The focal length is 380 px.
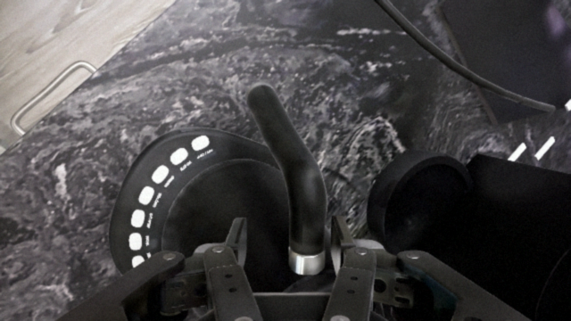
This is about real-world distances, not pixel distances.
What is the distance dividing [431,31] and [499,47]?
98mm

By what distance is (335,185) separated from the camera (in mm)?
423

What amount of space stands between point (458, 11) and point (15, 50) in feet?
3.64

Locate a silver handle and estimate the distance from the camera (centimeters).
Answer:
[52, 86], 41.4 centimeters

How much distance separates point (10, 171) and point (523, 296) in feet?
1.45

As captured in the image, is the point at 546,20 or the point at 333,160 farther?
the point at 546,20

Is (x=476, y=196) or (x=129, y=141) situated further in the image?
(x=476, y=196)

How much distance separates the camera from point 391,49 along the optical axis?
0.41m

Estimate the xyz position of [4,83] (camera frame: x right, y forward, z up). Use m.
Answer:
(-0.762, 1.038, 0.210)

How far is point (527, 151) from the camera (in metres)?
0.53

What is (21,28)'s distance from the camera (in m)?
1.03

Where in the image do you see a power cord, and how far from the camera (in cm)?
(455, 66), 36.3 cm

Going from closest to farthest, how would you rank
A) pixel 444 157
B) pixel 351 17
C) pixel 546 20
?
pixel 351 17 < pixel 444 157 < pixel 546 20

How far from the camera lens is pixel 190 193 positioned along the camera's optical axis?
0.964 feet

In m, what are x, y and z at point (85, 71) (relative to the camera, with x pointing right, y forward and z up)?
(-0.578, 1.104, 0.256)

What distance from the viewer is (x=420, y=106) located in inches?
17.53

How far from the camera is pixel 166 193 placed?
32.5cm

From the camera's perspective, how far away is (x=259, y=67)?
1.193ft

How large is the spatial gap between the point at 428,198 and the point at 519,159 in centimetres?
18.7
